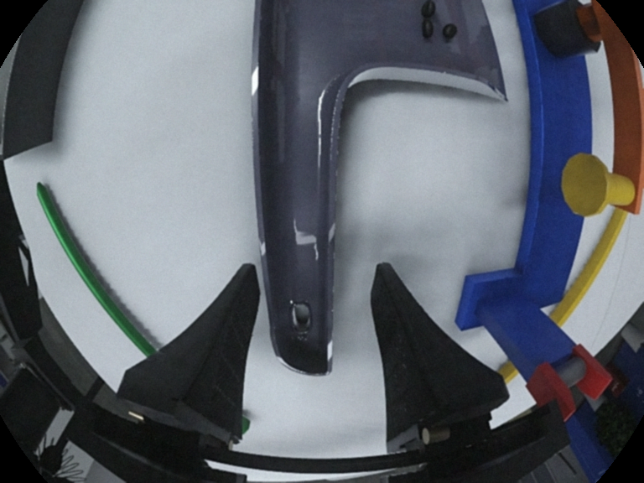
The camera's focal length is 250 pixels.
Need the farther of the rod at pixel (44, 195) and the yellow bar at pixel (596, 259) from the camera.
The yellow bar
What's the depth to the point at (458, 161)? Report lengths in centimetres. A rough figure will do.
11 centimetres
